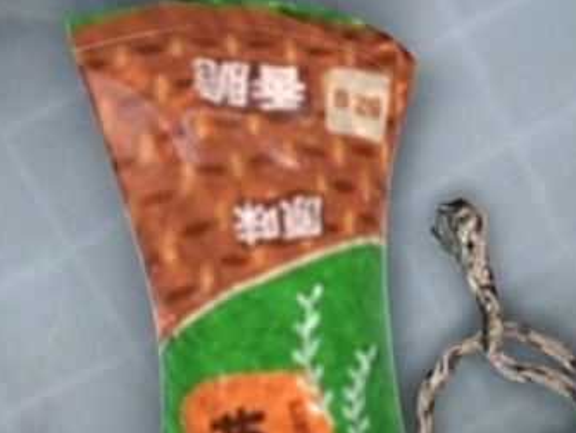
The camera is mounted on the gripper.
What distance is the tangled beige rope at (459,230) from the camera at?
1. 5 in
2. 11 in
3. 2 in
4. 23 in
2

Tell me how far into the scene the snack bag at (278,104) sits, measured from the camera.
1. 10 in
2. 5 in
1

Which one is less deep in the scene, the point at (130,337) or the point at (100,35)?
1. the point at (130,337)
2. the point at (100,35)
2

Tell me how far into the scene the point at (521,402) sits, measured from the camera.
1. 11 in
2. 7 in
1

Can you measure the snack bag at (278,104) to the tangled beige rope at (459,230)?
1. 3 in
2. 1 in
1

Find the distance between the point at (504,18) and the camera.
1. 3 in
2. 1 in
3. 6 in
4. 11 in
4

